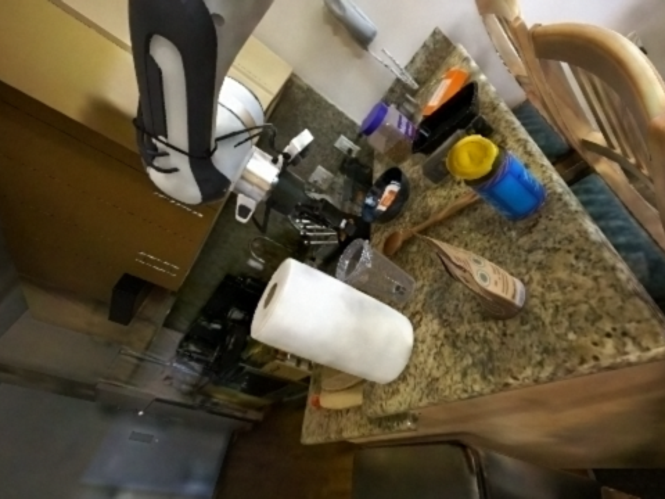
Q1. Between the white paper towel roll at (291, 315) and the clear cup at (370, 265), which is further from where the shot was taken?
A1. It would be the clear cup.

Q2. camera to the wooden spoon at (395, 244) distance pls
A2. It's 29.3 inches away.

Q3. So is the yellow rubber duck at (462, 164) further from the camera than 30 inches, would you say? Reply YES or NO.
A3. NO.

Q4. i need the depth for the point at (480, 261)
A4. 14.9 inches, roughly.

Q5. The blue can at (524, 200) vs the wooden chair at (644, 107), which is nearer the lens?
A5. Looks like the wooden chair.

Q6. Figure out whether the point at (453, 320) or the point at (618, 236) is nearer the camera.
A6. The point at (453, 320), I think.

